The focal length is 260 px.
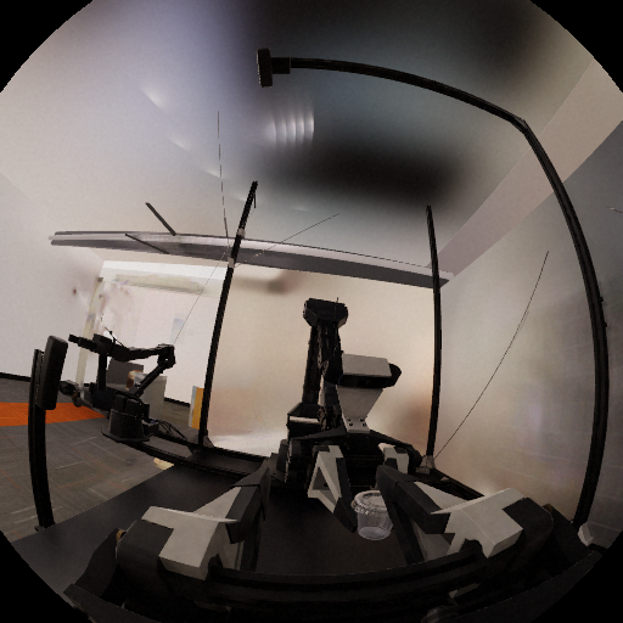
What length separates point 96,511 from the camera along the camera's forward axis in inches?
8.51

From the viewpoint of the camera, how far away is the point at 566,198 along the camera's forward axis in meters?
0.28

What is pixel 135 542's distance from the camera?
39 millimetres

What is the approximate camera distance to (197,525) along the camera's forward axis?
53 mm

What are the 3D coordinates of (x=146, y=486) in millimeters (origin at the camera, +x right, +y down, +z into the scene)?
(-328, 347, 367)

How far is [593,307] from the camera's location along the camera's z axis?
23.5 cm

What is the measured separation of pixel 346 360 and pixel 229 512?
0.23 metres

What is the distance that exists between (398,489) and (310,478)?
172mm

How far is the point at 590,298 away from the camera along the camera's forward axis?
238mm

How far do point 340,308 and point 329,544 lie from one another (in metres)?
0.50

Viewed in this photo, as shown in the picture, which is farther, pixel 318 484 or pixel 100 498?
pixel 100 498

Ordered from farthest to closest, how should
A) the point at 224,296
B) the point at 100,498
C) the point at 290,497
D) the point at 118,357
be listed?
1. the point at 100,498
2. the point at 224,296
3. the point at 118,357
4. the point at 290,497

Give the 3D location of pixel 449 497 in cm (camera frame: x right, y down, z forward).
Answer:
(5.7, 7.7, 7.9)

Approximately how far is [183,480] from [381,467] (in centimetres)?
54.9

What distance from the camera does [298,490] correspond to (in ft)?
1.72

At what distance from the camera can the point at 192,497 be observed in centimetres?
38.8

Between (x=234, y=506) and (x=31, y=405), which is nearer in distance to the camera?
(x=234, y=506)
